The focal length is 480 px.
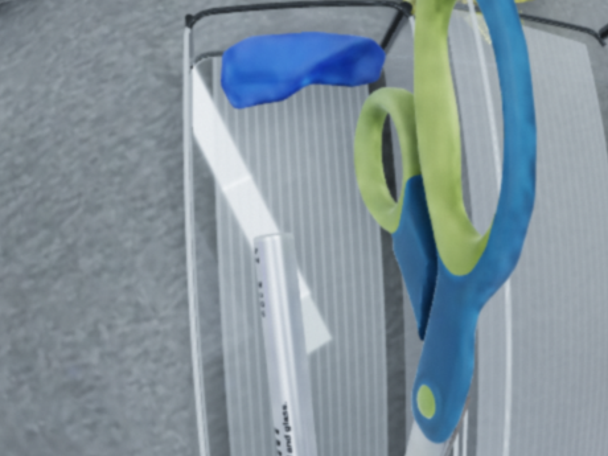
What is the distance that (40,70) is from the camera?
0.532 feet

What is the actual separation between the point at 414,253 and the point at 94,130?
0.391 ft

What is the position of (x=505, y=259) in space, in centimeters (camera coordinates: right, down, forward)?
(4.2, 0.6, 9.6)

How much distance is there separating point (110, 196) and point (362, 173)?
0.288 feet

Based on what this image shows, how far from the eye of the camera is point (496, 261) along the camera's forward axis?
96 mm

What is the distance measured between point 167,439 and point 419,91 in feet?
0.459

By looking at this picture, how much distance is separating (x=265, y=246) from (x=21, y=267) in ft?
0.300

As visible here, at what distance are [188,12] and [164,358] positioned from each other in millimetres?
130

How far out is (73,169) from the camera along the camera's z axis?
0.161 metres

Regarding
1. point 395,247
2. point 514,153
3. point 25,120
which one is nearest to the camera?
point 514,153

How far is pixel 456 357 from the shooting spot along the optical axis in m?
0.108

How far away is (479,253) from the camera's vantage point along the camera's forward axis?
0.324 feet

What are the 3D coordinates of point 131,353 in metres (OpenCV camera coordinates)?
(-0.060, 0.043, 0.157)

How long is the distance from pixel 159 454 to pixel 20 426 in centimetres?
5.5

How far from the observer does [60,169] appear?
0.160m

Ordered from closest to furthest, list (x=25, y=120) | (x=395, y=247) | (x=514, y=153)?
1. (x=514, y=153)
2. (x=395, y=247)
3. (x=25, y=120)

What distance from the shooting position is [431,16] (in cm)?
11.4

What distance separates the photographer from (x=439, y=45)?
11.7 cm

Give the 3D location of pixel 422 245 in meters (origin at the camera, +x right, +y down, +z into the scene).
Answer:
(0.031, 0.004, 0.123)

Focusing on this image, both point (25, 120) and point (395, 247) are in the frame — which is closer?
point (395, 247)

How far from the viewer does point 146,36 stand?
168 millimetres

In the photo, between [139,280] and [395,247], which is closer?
[395,247]
